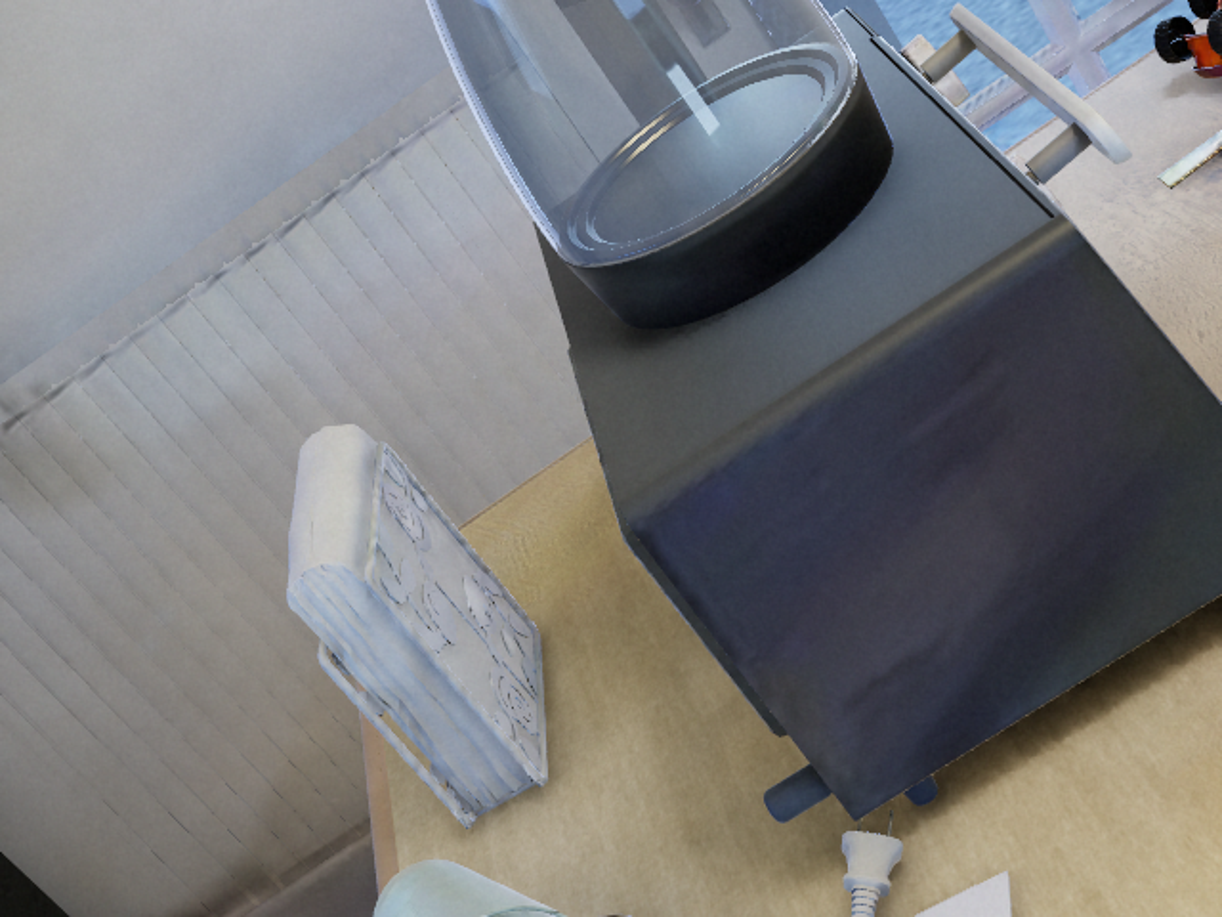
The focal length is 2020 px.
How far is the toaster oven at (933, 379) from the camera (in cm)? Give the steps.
Real span ~ 21.2 cm
Opposite edges: (626, 545), (1120, 280)
Apparent span = sqrt((1120 - 626)**2 + (545 - 280)**2) = 561 px
Distance from the camera = focal length * real span / apparent span = 2020 * 21.2 / 561 = 76.3 cm
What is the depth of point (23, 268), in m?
2.241
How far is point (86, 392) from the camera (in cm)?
230.6
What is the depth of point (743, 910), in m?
0.888
